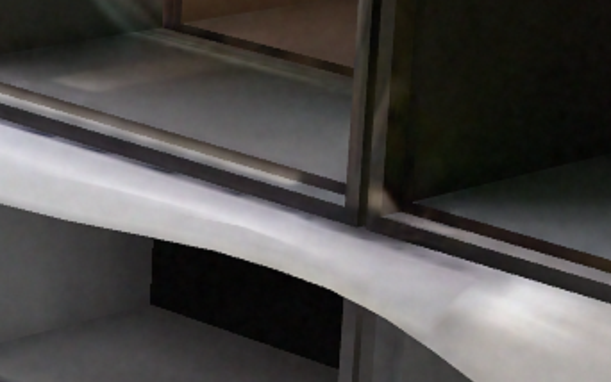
1. Identify whichever of the spot at pixel (322, 172) and the spot at pixel (106, 363) lies farther from the camera.
the spot at pixel (106, 363)
2. Please give distance of the spot at pixel (149, 311) from the spot at pixel (106, 363).
2.6 inches
3. Report the depth value at the spot at pixel (149, 311).
45.7 inches
